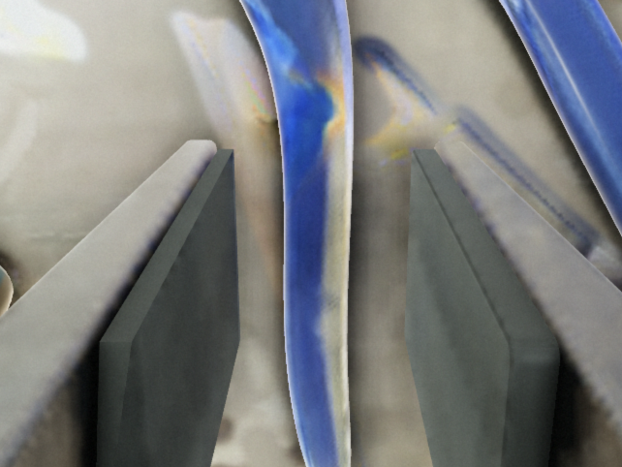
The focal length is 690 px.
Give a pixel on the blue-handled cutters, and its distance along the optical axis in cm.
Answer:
(300, 6), 9.0 cm

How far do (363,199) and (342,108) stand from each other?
0.067ft

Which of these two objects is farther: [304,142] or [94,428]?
[304,142]

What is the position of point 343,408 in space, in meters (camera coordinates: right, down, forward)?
(0.005, 0.029, 0.117)

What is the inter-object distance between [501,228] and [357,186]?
0.054m

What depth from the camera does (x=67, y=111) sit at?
4.10 inches

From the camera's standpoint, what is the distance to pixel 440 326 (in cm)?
6.9

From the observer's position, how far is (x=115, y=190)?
0.358 ft

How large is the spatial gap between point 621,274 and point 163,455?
0.319ft

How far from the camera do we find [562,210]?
0.386ft

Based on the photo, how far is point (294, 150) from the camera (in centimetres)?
10.0

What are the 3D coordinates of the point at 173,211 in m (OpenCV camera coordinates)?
(-0.013, -0.002, 0.066)

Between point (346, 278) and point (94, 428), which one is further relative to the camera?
point (346, 278)

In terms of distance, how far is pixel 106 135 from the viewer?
0.106m

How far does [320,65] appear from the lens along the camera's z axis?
9.4 centimetres

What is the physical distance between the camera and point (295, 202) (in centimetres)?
10.3

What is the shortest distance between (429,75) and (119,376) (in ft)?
0.257
